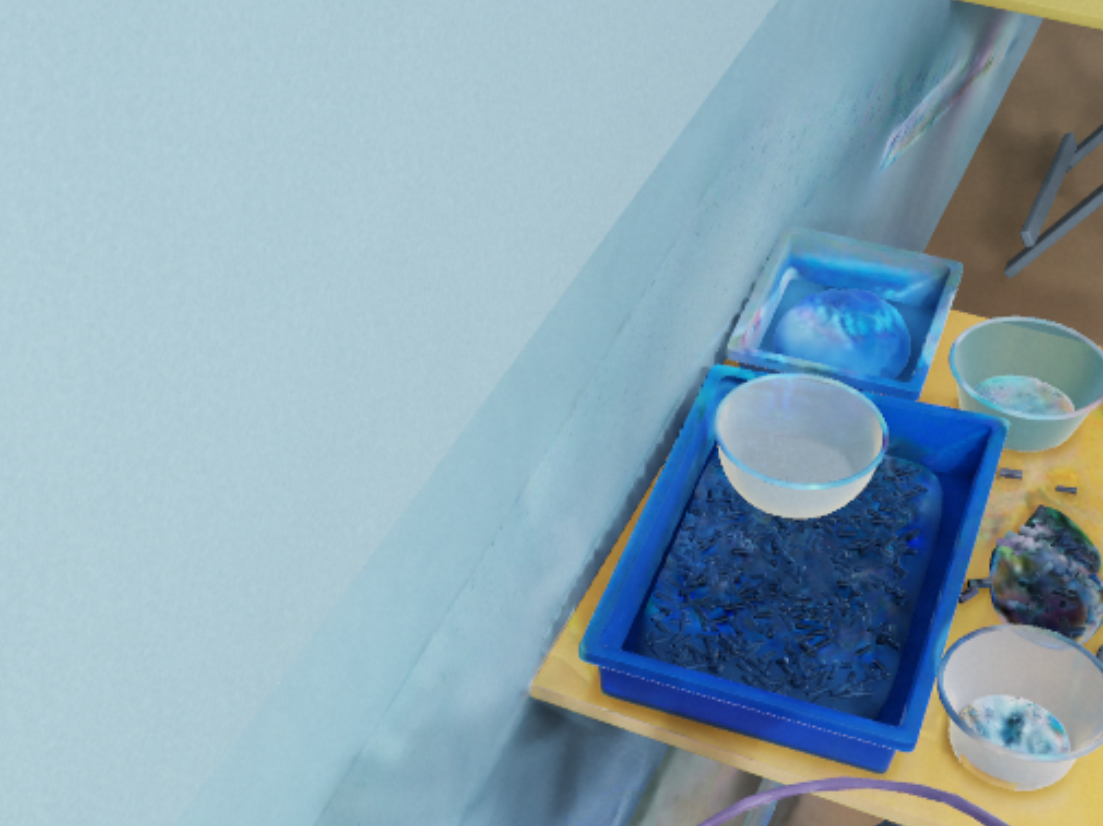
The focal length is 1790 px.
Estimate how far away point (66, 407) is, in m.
0.664
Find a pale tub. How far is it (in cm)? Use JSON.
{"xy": [1023, 337], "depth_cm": 159.0}
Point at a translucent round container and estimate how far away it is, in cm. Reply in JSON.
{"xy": [1069, 674], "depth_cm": 131.6}
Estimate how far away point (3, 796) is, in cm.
70.8
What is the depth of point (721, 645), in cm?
136.1
